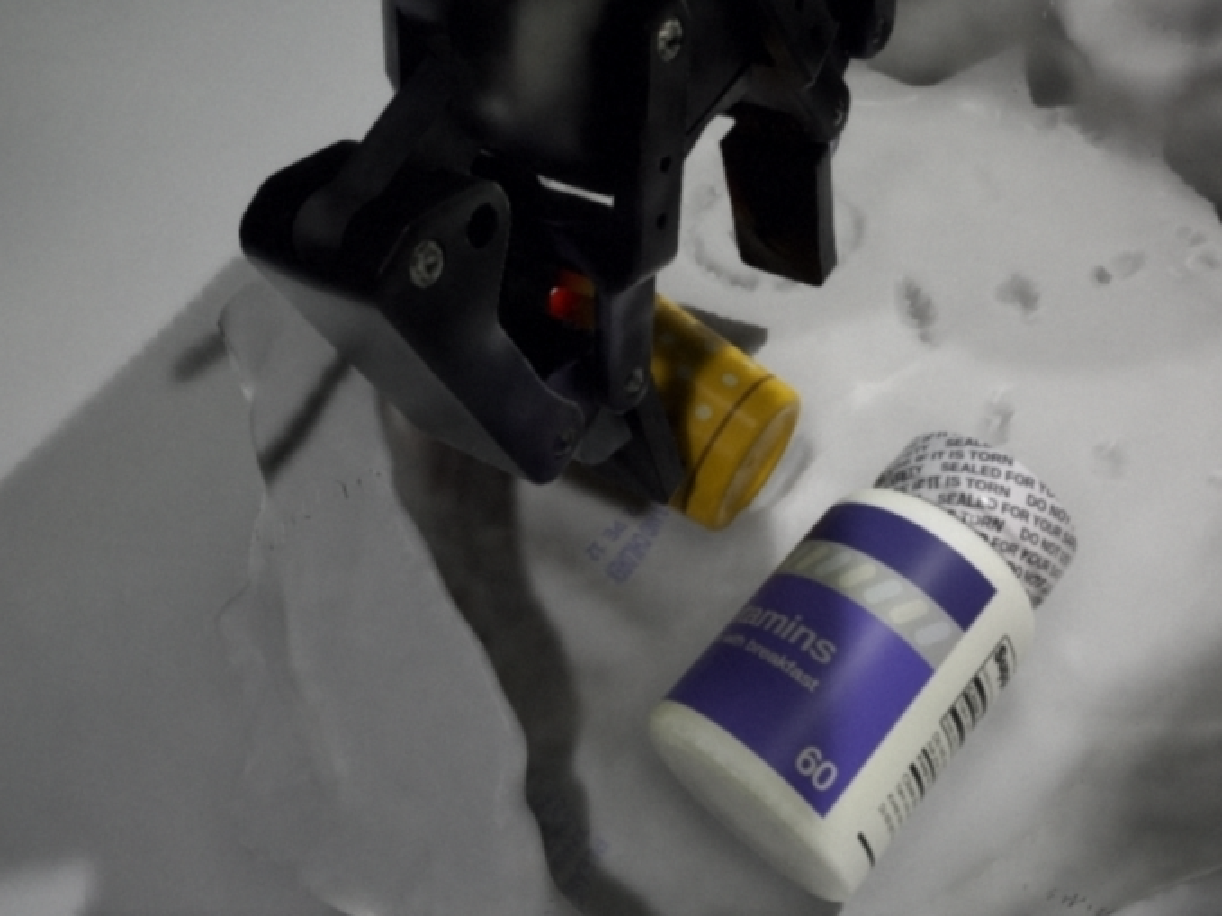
the white purple container at pixel (x=895, y=699) real width: 45 mm
the white purple container at pixel (x=895, y=699) end-to-end length: 74 mm
the white purple container at pixel (x=895, y=699) camera distance: 185 mm
